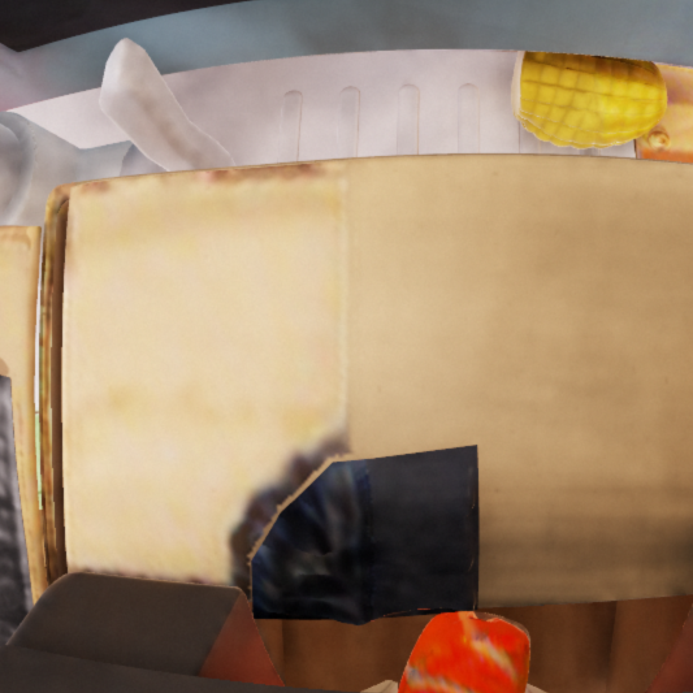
The scene depth at the spot at pixel (516, 295) is 71mm.
Comparing the spot at pixel (366, 631) and the spot at pixel (222, 105), the more distant object is the spot at pixel (222, 105).
Comparing the spot at pixel (216, 468) with the spot at pixel (432, 33), the object at greater depth is the spot at pixel (432, 33).
The camera is separated from the spot at pixel (349, 169) by 74mm.
Straight-line distance, the spot at pixel (432, 33) to the spot at pixel (349, 169): 82mm.
The camera sees the spot at pixel (321, 459) at a depth of 74mm.
